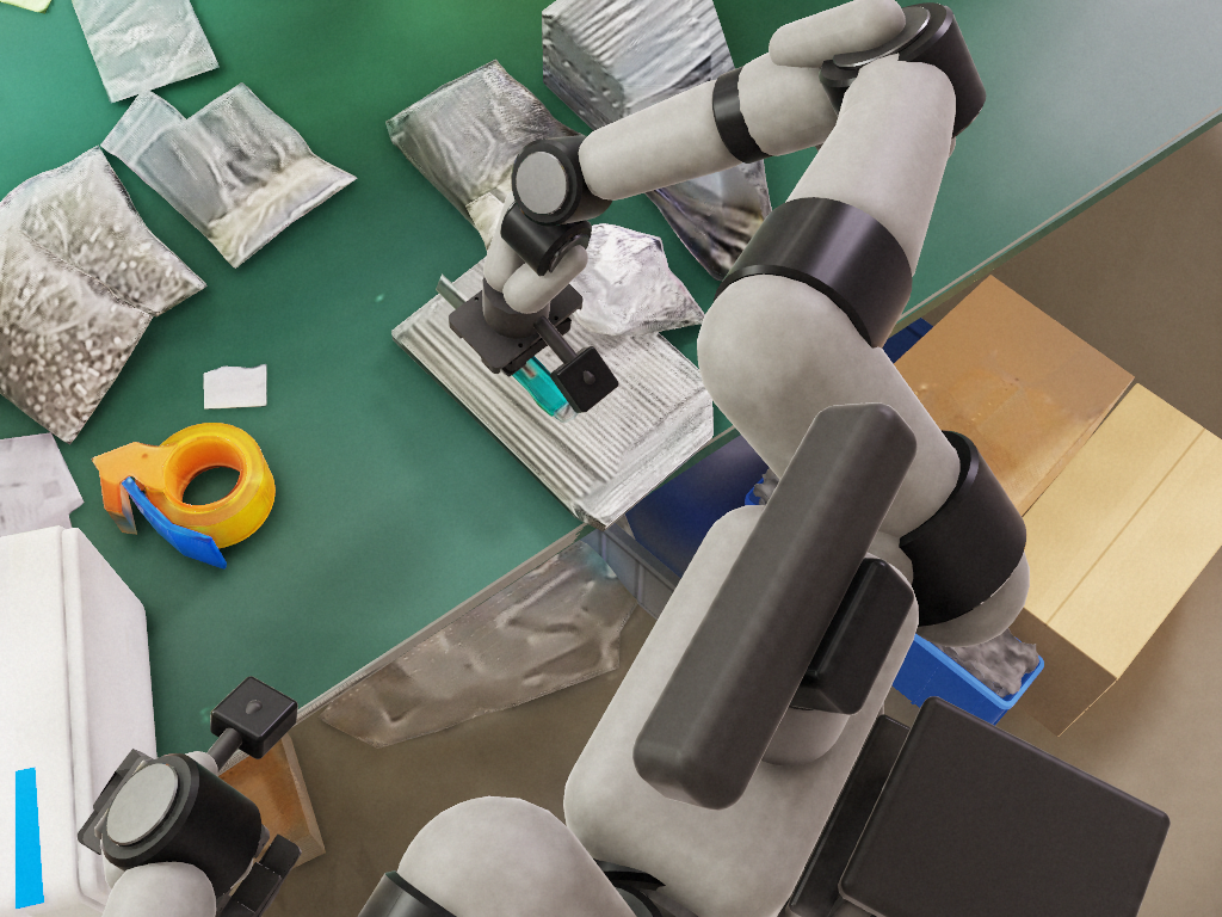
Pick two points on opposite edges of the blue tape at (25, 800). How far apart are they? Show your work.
Physical size: about 9.6 cm
Opposite edges: (29, 768), (29, 906)
Size in the image = 906 - 768 = 138 px
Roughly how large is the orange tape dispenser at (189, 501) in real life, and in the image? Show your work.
Physical size: about 14.6 cm
Opposite edges: (115, 523), (273, 478)
Size in the image = sqrt((273 - 115)^2 + (523 - 478)^2) = 164 px
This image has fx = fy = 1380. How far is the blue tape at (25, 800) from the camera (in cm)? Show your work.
Depth = focal length * physical size / size in the image = 1380 * 9.6 / 138 = 96.0 cm
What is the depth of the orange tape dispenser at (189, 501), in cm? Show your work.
Depth = focal length * physical size / size in the image = 1380 * 14.6 / 164 = 122.9 cm
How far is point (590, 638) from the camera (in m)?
1.956
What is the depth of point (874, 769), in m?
0.747
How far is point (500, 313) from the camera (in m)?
1.129
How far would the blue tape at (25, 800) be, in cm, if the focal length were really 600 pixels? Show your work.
Depth = focal length * physical size / size in the image = 600 * 9.6 / 138 = 41.7 cm
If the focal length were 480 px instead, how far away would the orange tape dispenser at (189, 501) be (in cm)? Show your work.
Depth = focal length * physical size / size in the image = 480 * 14.6 / 164 = 42.7 cm
